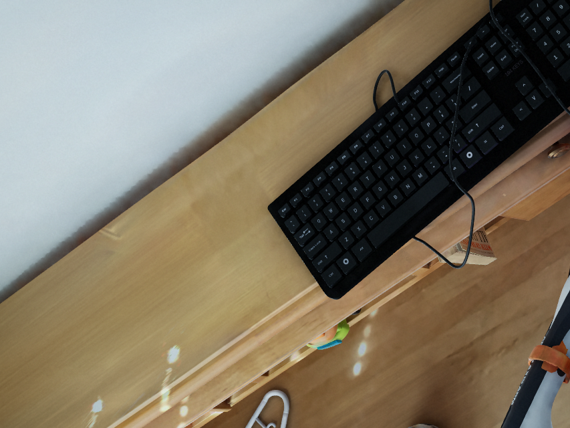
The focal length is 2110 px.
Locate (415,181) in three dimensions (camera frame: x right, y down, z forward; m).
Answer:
(0.142, -0.035, 2.308)

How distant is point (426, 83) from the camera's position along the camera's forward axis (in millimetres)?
2300

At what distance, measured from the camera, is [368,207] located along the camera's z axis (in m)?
2.333

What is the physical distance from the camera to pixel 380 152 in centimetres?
232.7

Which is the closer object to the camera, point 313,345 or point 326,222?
point 326,222

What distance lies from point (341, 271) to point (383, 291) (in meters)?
0.080

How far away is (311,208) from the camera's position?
2.369 metres

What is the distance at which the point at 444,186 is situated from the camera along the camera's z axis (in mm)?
2287

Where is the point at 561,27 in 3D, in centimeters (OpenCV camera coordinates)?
(29.1, -19.7, 222.3)

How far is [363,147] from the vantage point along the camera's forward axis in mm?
2340

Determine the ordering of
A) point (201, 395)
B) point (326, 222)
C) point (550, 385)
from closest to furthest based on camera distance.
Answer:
point (550, 385)
point (326, 222)
point (201, 395)

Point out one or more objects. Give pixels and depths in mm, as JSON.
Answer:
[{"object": "white hanger", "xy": [287, 406], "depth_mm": 2886}]

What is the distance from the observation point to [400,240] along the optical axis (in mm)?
2317

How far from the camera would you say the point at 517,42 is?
2.248m

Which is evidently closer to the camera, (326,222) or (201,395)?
(326,222)

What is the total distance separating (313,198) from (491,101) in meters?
0.241

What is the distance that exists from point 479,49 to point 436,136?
0.106 meters

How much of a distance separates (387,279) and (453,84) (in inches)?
9.88
